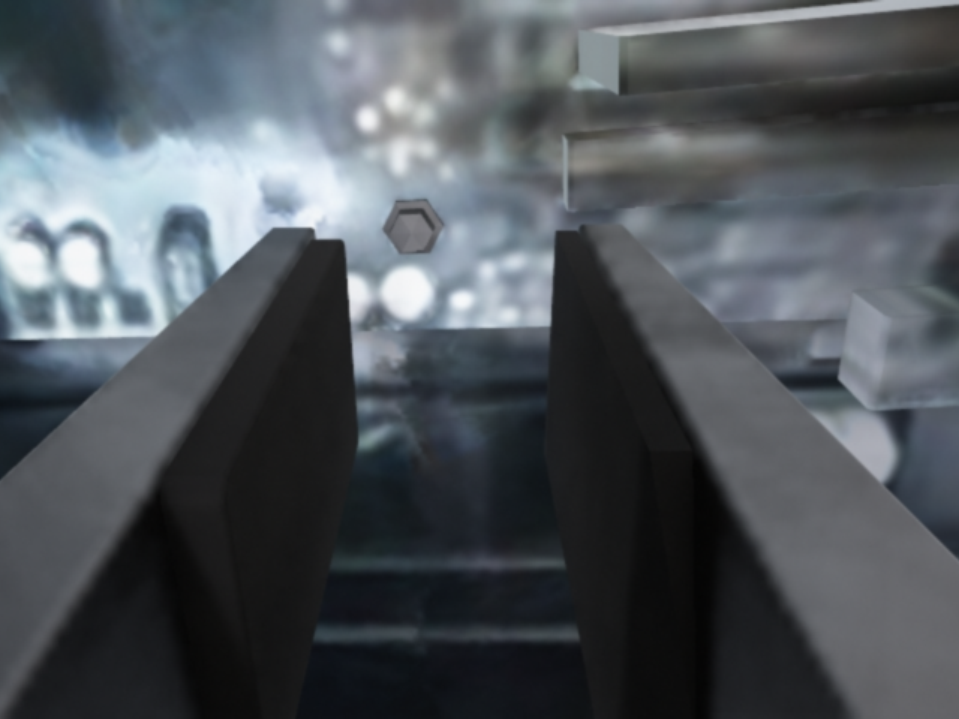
The side offset from the fingertips to the hexagonal screw seen at (417, 235) works out to 0.4 centimetres to the left.
With the gripper as reference, pixel (36, 279) sits to the left.
Horizontally, pixel (630, 132) is offset from the gripper to the right.
Along where the gripper points, the separation between its tips and the hexagonal screw seen at (417, 235) is 1.9 centimetres.
